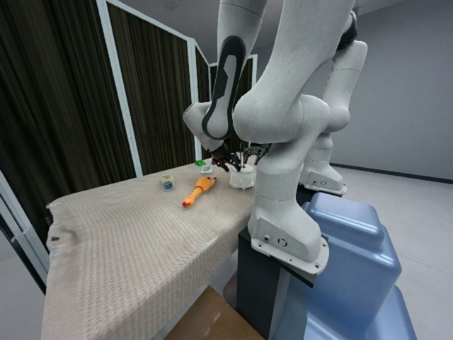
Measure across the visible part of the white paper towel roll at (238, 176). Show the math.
True size ≈ 11.5 cm
Opposite edges: (230, 176), (252, 176)
Apparent size = 252 - 230 = 22 px
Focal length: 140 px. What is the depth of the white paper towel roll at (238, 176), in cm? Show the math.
Distance from the camera = focal length · true size / apparent size = 140 · 11.5 / 22 = 73.2 cm
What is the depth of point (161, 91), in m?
1.128
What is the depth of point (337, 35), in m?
0.225
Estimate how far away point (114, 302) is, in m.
0.271
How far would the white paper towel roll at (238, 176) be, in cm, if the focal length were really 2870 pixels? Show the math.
Distance from the camera = focal length · true size / apparent size = 2870 · 11.5 / 22 = 1500.2 cm
